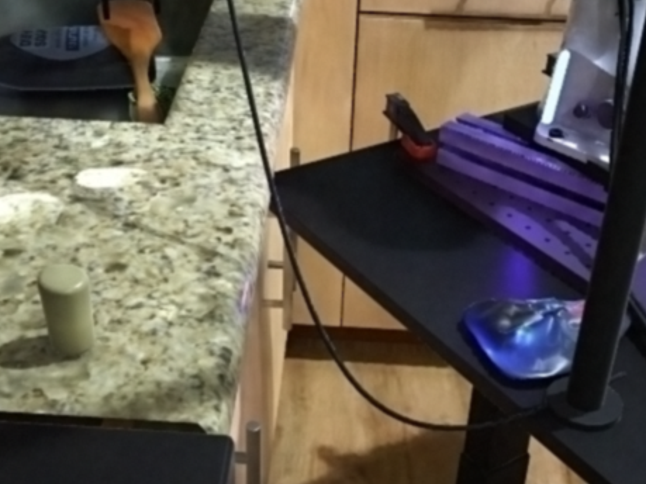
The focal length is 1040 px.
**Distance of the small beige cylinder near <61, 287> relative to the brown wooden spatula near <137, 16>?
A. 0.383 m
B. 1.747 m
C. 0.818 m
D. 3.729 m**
C

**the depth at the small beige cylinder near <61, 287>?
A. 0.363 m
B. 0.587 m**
B

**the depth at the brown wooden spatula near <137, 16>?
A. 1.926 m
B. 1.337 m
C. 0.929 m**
B

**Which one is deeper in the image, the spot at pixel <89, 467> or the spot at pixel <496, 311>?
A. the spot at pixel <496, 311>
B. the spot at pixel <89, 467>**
A

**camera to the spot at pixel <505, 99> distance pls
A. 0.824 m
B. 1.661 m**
B

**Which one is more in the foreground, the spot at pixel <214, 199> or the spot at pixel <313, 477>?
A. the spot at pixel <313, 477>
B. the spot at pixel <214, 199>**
B

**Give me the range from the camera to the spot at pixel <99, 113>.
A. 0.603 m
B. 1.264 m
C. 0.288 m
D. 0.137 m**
B

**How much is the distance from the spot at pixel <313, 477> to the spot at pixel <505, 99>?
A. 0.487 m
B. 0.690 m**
B

